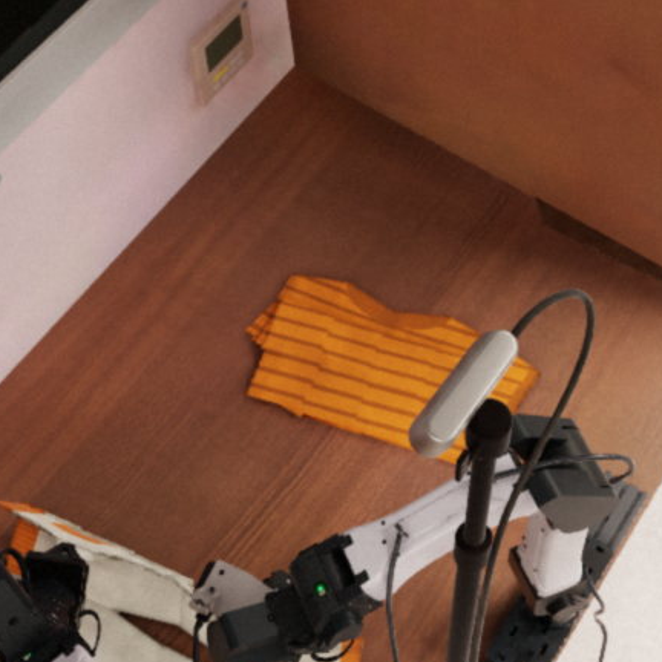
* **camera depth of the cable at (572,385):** 0.94 meters.
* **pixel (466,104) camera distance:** 1.91 meters.
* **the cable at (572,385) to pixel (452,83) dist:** 1.02 meters.
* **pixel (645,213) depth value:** 1.84 meters.
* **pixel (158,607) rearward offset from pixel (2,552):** 0.24 meters.
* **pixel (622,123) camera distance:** 1.72 meters.
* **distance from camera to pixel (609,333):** 1.86 meters.
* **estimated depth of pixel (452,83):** 1.89 meters.
